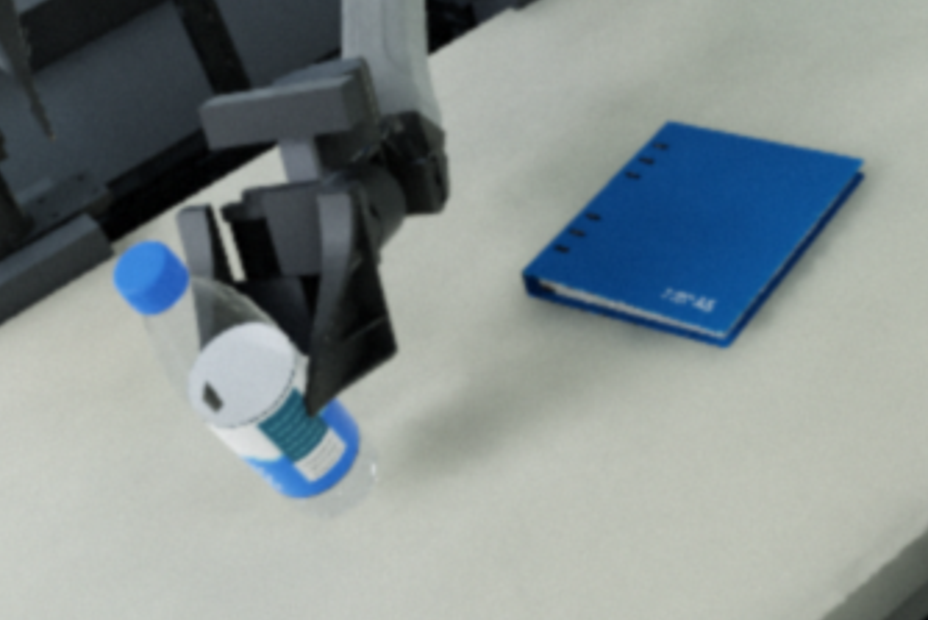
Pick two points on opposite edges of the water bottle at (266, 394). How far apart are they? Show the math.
Actual span ≈ 5.9 cm
Edges: (222, 439), (302, 358)
Apparent span = sqrt((302 - 222)^2 + (439 - 358)^2) = 114 px
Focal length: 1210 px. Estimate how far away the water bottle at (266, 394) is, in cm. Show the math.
Depth = focal length * actual span / apparent span = 1210 * 5.9 / 114 = 62.6 cm
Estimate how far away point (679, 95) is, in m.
0.967
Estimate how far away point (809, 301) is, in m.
0.744
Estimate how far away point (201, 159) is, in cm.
121.5
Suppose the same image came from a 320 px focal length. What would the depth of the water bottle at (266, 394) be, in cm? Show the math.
Depth = focal length * actual span / apparent span = 320 * 5.9 / 114 = 16.6 cm
